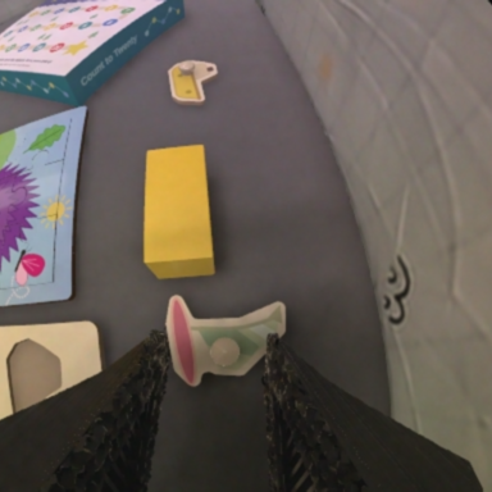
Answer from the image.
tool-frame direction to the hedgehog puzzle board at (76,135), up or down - up
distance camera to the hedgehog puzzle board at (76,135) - 16.9 centimetres
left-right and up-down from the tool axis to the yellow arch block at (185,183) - 1.6 centimetres left; 4.7 centimetres up
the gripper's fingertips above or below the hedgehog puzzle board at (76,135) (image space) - below
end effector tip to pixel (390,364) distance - 9.8 centimetres
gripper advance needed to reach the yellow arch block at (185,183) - 5.2 centimetres
